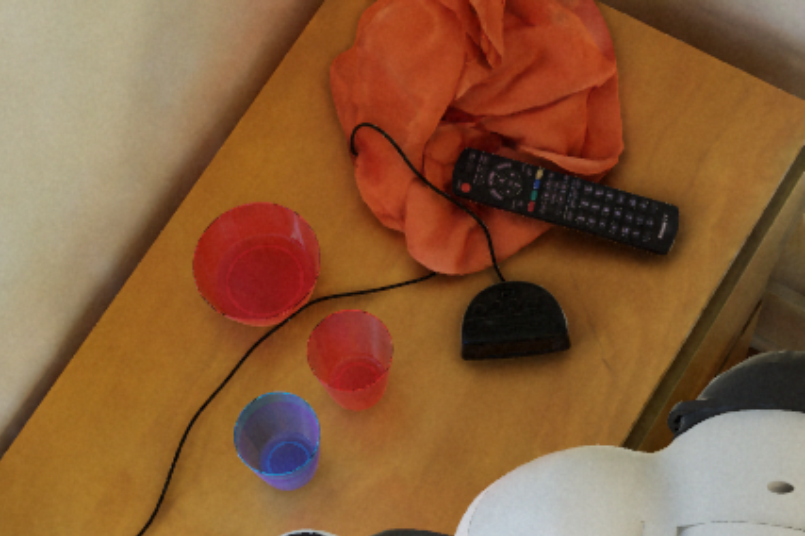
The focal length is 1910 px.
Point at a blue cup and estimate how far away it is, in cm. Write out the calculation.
Pixel: (281, 435)
Edges: (277, 392), (277, 488)
Size in the image = 488 - 392 = 96 px
True size ≈ 8.6 cm
Distance = focal length · true size / size in the image = 1910 · 8.6 / 96 = 171.1 cm
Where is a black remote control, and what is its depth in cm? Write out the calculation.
Pixel: (545, 187)
Edges: (454, 169), (676, 233)
Size in the image = √((676 - 454)² + (233 - 169)²) = 231 px
True size ≈ 21.4 cm
Distance = focal length · true size / size in the image = 1910 · 21.4 / 231 = 176.9 cm
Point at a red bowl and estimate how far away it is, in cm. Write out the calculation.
Pixel: (246, 276)
Edges: (198, 243), (316, 282)
Size in the image = √((316 - 198)² + (282 - 243)²) = 124 px
True size ≈ 11.8 cm
Distance = focal length · true size / size in the image = 1910 · 11.8 / 124 = 181.8 cm
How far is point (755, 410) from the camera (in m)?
0.980
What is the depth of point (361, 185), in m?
1.805
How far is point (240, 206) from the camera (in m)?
1.793
